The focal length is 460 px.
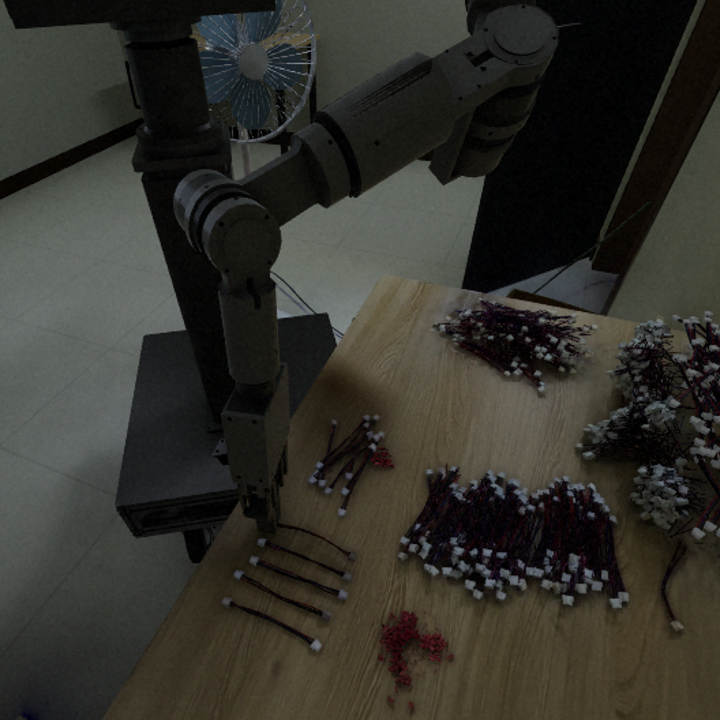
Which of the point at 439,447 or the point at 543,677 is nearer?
the point at 543,677

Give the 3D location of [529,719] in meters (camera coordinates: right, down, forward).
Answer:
(0.160, 0.344, 0.426)

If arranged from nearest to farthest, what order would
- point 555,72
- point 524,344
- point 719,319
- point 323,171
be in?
point 323,171, point 524,344, point 719,319, point 555,72

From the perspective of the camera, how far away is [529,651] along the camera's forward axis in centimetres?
47.2

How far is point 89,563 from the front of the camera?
122.8 cm

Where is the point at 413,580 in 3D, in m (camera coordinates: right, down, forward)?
(0.061, 0.257, 0.522)

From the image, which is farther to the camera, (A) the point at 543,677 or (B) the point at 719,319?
(B) the point at 719,319

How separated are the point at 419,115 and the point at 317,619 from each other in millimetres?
493

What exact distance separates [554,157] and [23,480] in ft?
7.66

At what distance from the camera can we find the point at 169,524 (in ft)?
3.26

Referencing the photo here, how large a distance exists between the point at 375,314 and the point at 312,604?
56.5cm

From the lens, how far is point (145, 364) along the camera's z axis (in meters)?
1.26

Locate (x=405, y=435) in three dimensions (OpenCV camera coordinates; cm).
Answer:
(6.4, 11.6, 68.9)

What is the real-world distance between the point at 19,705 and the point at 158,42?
1.40m

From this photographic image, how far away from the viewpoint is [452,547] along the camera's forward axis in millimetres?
540

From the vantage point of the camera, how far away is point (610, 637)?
1.600 ft

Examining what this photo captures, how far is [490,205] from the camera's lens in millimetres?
1999

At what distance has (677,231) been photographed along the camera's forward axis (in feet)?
4.39

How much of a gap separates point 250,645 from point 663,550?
0.49 meters

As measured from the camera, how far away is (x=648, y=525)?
59.2 centimetres

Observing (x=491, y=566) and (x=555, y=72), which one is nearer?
(x=491, y=566)

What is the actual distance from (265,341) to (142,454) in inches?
31.56

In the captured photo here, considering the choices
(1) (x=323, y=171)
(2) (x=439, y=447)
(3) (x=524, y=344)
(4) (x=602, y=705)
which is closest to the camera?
(1) (x=323, y=171)
